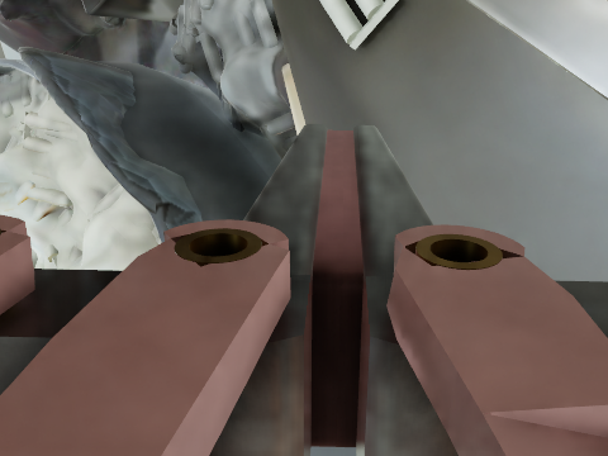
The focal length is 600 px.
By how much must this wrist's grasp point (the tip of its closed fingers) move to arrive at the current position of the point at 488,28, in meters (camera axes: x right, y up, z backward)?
(0.057, 0.061, -0.098)

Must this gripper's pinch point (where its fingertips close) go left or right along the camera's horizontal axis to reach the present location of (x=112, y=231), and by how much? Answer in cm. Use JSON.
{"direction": "left", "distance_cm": 9.7}

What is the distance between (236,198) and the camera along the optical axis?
0.302 m

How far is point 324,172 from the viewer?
0.259 ft

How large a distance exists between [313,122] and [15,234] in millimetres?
227

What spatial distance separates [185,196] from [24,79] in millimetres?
156

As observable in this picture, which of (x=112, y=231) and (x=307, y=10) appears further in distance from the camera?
(x=112, y=231)

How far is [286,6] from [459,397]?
0.258m

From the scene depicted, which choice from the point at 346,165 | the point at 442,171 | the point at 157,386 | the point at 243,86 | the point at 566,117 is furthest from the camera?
the point at 243,86

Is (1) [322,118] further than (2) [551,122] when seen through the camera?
Yes

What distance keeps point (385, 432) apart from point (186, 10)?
33.8 centimetres

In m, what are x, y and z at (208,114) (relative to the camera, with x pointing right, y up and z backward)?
(-0.054, 0.064, -0.342)

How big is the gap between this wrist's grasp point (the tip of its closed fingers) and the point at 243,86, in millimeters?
221

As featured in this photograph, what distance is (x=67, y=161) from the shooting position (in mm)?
324

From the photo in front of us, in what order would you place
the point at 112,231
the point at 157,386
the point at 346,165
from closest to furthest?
the point at 157,386 → the point at 346,165 → the point at 112,231

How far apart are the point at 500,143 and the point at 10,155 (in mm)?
257

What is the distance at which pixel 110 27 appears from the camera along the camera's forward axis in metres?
0.496

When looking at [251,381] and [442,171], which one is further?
[442,171]

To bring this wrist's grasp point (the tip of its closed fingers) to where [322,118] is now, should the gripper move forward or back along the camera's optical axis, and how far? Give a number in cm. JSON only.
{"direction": "forward", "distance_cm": 15.5}

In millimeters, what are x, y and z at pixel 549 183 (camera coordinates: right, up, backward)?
(83, 15, -198)

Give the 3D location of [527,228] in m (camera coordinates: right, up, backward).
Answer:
(0.079, 0.000, -0.205)

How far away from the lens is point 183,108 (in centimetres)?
33.7

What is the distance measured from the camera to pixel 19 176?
33.5 cm

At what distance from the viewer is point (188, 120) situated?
1.078 feet

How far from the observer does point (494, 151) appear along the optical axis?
0.209 m

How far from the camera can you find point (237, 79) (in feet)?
1.018

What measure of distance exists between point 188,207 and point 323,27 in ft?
0.326
